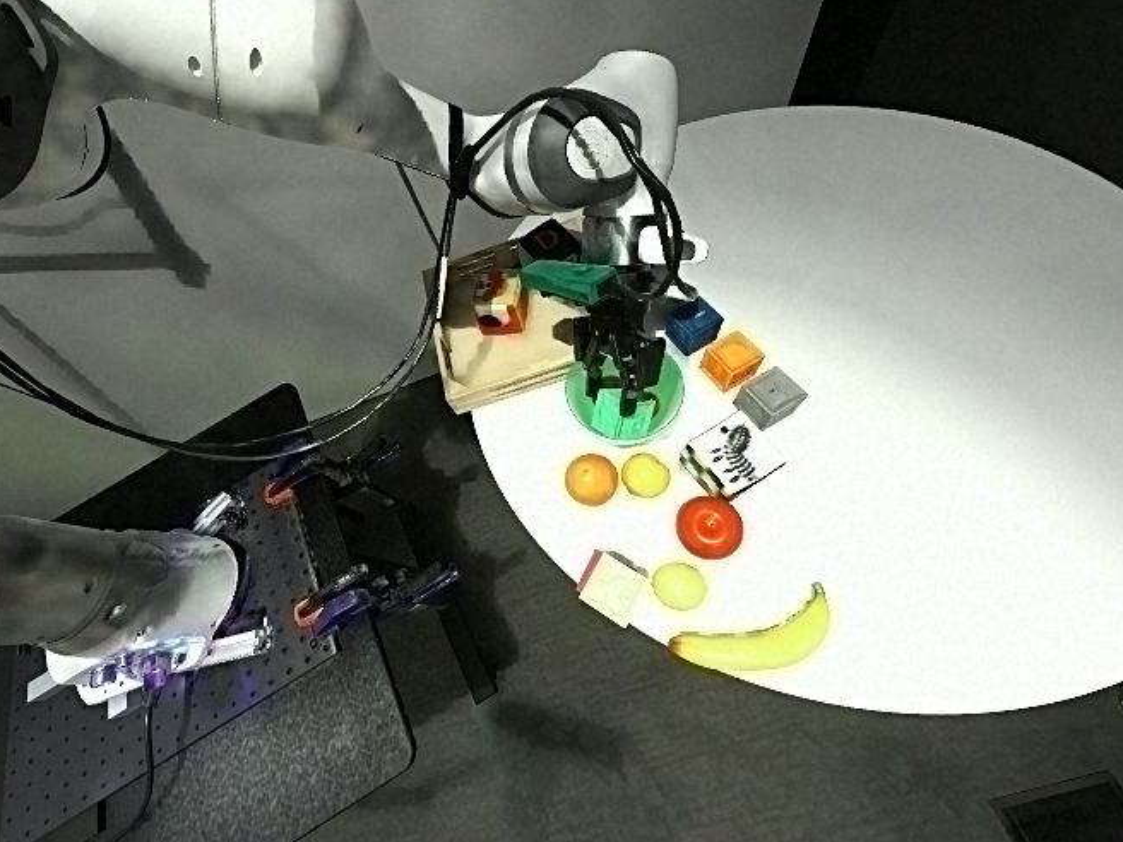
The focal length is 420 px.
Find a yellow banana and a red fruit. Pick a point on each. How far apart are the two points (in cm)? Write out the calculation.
Yellow banana: pixel (745, 652), depth ≈ 44.3 cm
Red fruit: pixel (714, 534), depth ≈ 46.5 cm
Gap in the image plane ≈ 12.1 cm
Depth gap = 46.5 - 44.3 = 2.2 cm
Total distance = √(gap in the image plane² + depth gap²) = √(12.1² + 2.2²) = 12.3 cm
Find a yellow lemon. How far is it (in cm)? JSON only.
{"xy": [685, 579], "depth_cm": 47.0}
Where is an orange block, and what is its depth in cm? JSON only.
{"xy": [719, 356], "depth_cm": 57.6}
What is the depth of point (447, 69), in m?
0.815
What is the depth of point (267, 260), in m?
1.048
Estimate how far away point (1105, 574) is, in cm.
43.7
